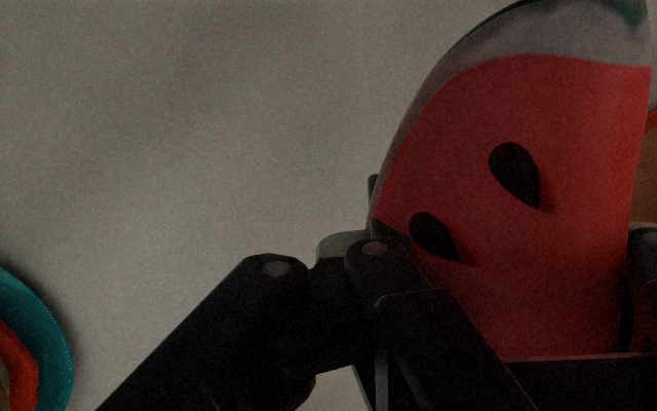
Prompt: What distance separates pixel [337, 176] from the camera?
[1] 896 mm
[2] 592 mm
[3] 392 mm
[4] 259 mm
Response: 4

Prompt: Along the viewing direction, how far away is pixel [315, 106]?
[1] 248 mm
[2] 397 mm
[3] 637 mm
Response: 1

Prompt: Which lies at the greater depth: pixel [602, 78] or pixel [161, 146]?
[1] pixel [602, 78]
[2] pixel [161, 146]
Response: 2

